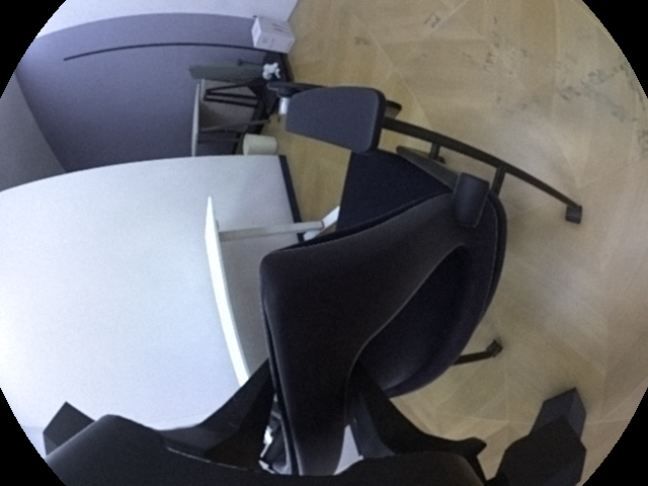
> depth check: the black chair at column 326, row 298 beyond the spot at pixel column 400, row 28?
no
> Along the viewing direction, how far away is the spot at pixel column 424, row 200?
21.9 cm
> What's the straight distance from the black chair at column 326, row 298 over to the spot at pixel column 396, row 33?
129.4 cm
> Does the spot at pixel column 477, row 367 lie farther from the camera than the spot at pixel column 274, row 185?
no
